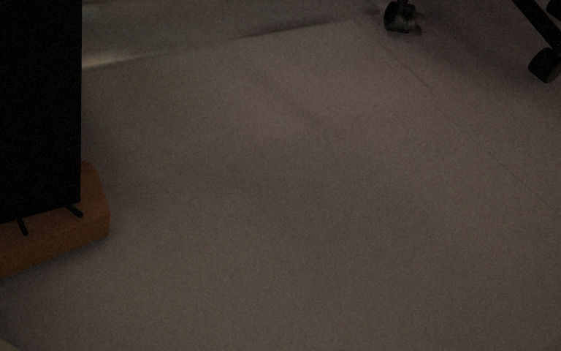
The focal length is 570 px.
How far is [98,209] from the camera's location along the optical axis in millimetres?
637

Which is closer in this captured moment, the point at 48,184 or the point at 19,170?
the point at 19,170

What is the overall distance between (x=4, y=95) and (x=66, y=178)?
0.438ft

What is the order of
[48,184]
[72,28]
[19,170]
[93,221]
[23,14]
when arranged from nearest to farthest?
[23,14] → [72,28] → [19,170] → [48,184] → [93,221]

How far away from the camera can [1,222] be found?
1.936 feet

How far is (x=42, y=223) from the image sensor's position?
60.7 centimetres

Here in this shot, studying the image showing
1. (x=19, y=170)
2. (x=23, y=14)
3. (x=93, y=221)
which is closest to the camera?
(x=23, y=14)

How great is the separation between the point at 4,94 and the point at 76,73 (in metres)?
0.062

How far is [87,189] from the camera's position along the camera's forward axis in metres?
0.652

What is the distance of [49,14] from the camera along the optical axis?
45.3cm

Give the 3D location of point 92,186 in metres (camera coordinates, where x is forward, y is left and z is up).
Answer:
(0.657, 0.216, -0.012)

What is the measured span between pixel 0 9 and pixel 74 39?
0.065 m

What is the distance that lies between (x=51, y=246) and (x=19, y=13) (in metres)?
0.268

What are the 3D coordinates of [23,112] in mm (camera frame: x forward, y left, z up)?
(507, 228, 56)

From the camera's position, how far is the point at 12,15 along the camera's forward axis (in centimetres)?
43.7

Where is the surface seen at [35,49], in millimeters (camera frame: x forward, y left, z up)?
(468, 201, 103)

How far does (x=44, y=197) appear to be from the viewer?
0.598 metres

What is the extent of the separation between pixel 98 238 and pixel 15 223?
9.3 centimetres

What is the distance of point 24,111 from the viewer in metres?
0.506

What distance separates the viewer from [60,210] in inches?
24.57

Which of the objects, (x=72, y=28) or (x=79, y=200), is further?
(x=79, y=200)

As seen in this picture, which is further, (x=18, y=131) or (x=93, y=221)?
(x=93, y=221)

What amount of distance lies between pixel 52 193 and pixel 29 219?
0.039m
